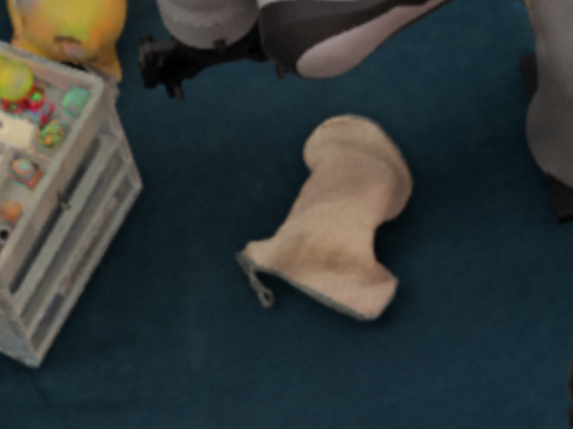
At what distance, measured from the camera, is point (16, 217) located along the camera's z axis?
4227 millimetres

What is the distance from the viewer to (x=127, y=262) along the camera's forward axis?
14.669 ft

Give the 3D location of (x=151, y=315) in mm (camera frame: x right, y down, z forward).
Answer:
(-128, 95, 4449)

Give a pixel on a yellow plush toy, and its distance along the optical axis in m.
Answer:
[63,14], 4.486 m

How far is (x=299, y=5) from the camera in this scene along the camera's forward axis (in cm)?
387.6

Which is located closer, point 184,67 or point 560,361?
point 184,67

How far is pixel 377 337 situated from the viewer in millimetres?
4421

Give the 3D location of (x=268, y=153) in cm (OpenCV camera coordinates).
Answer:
(-1.7, -5.8, 449.9)

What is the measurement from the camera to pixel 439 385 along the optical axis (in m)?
4.397

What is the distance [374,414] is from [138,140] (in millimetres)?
364

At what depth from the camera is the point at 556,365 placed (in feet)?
14.417

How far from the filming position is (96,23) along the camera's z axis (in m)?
4.485

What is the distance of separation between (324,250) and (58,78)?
0.313 meters

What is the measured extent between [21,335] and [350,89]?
41.7 centimetres

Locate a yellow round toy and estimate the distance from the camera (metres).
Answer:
(9, 76), 4.273 metres

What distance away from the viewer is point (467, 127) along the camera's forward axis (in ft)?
14.735

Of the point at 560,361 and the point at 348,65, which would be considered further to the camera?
the point at 560,361

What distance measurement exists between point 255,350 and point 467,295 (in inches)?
8.14
